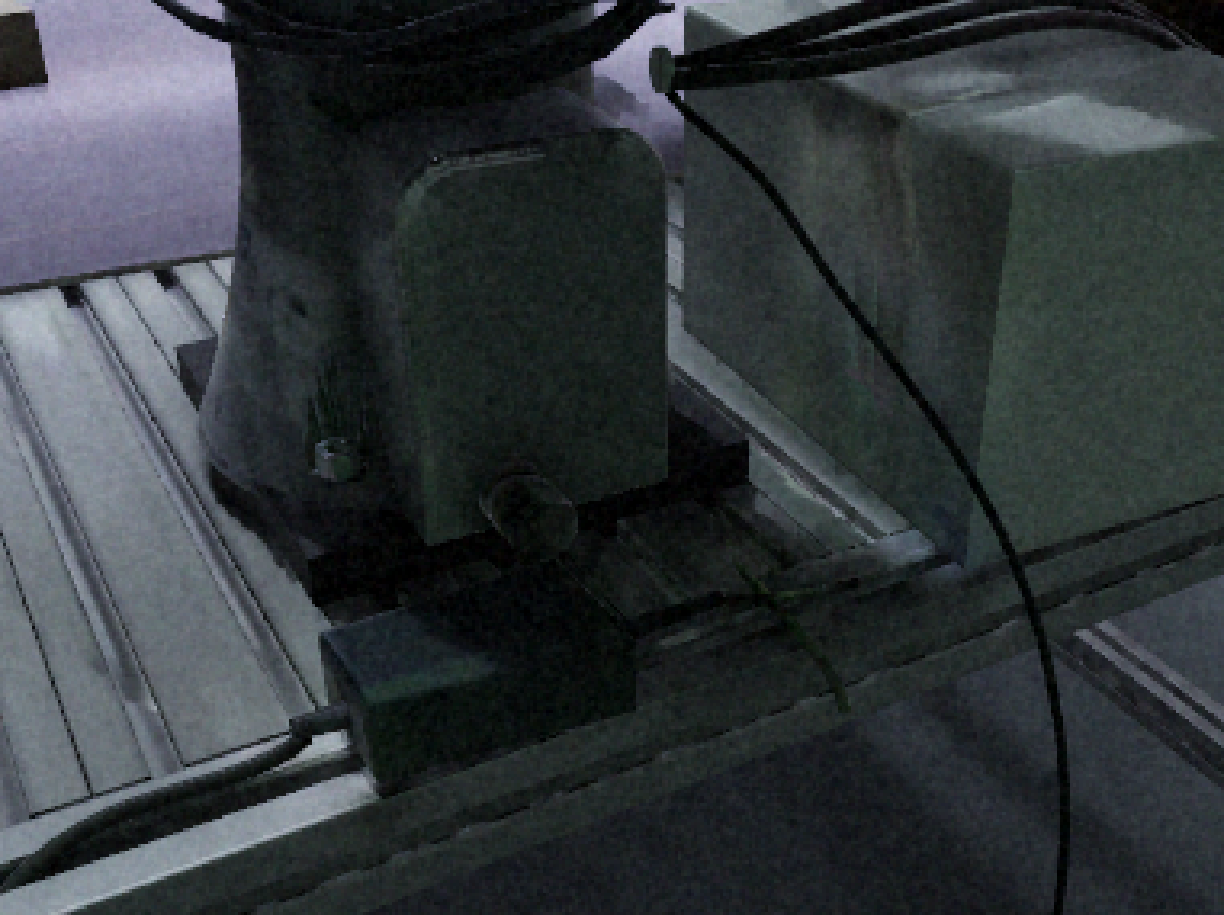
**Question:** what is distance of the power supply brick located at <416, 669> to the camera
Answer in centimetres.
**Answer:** 45.3 cm

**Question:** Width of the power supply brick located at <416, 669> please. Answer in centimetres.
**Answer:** 5.6 cm

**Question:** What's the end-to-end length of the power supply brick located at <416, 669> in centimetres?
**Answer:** 8.7 cm

